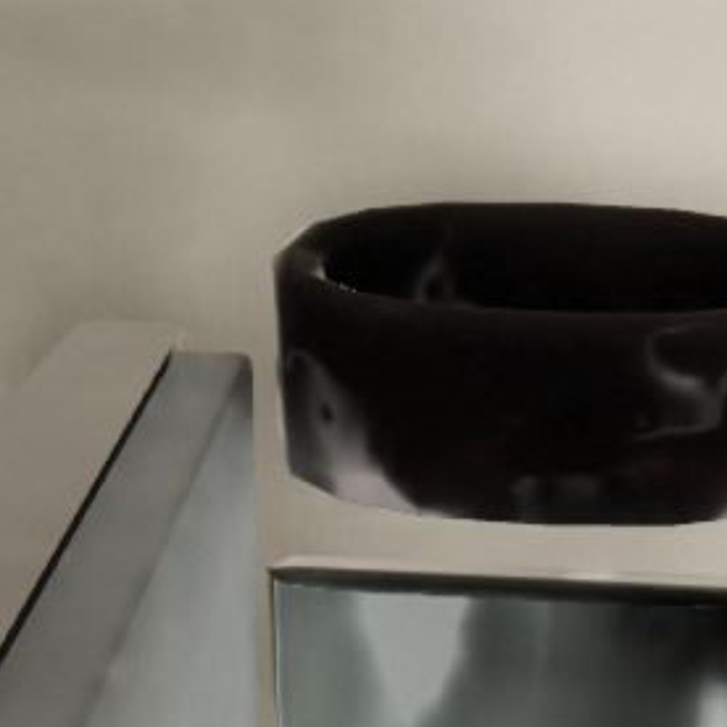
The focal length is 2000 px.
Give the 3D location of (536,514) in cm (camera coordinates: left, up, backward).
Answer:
(-0.7, -0.6, -7.7)

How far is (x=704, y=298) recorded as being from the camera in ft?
0.268

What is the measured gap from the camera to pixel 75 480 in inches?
2.67

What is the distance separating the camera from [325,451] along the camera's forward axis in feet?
0.257

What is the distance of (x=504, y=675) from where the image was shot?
0.287ft

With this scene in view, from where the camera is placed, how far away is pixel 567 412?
0.074 m

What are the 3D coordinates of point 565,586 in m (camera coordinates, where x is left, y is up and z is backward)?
(-0.009, -0.010, -0.086)

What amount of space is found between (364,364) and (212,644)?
0.039ft

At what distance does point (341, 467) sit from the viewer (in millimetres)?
78

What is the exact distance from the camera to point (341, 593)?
3.39 inches

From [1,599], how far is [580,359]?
0.025 m

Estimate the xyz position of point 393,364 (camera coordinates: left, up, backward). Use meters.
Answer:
(-0.001, 0.000, -0.075)

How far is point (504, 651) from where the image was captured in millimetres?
87

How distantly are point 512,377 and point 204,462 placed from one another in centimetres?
1.2

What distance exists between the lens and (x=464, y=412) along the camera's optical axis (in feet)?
0.246
